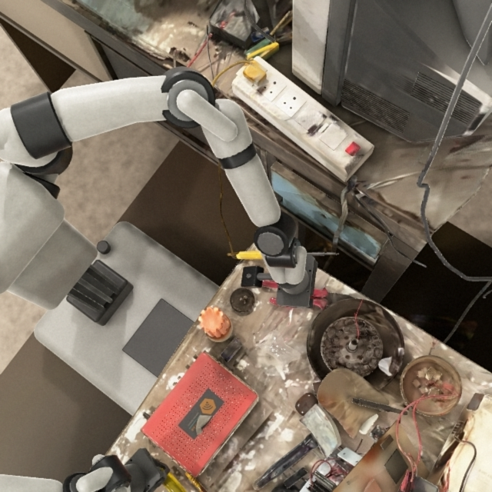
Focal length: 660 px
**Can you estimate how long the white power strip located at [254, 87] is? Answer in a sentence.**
Along its longest axis, the white power strip located at [254, 87] measures 0.30 meters.

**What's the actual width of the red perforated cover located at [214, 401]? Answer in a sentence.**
For the red perforated cover located at [214, 401], the width is 0.20 meters.

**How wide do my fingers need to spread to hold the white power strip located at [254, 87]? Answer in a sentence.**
The physical width of the white power strip located at [254, 87] comes out to 0.09 meters.

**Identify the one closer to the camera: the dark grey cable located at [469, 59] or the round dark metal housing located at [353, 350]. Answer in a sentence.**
Checking the dark grey cable located at [469, 59] against the round dark metal housing located at [353, 350], the one with less depth is the dark grey cable.

